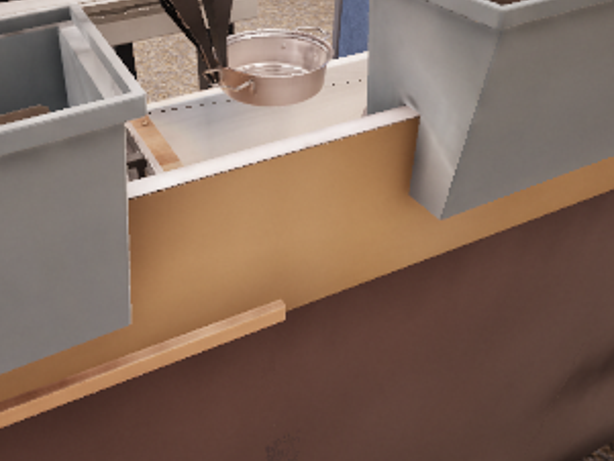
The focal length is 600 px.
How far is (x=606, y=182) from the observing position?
43.7 centimetres

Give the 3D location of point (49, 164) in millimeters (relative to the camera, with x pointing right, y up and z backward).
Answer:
(-78, 20, -172)

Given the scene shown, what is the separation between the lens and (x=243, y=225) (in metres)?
0.28

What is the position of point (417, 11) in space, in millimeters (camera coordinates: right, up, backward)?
(49, 99, -276)

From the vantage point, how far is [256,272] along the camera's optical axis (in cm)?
30.8

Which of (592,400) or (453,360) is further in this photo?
(592,400)

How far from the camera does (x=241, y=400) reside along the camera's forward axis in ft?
1.23

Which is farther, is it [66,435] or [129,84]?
[66,435]

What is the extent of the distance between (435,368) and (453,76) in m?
0.28

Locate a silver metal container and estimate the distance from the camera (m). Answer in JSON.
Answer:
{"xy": [266, 66], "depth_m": 0.523}

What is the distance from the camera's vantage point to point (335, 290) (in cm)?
35.2

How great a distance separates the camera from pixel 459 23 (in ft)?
0.84

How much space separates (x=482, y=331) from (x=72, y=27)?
14.93 inches

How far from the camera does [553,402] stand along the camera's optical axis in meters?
0.67

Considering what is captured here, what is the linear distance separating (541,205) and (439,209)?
0.433 ft

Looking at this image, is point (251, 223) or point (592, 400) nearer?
point (251, 223)

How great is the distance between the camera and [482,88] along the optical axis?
0.850ft

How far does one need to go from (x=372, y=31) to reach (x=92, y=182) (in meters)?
0.18
